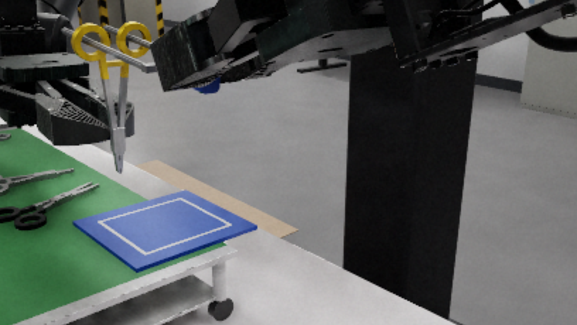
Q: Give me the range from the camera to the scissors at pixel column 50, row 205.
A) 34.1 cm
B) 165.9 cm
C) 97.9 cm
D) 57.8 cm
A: D
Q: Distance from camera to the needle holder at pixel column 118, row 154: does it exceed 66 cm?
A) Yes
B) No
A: B
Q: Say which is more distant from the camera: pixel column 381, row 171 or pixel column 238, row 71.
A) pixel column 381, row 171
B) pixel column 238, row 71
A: A
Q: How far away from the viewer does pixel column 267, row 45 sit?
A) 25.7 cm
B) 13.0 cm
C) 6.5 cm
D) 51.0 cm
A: A
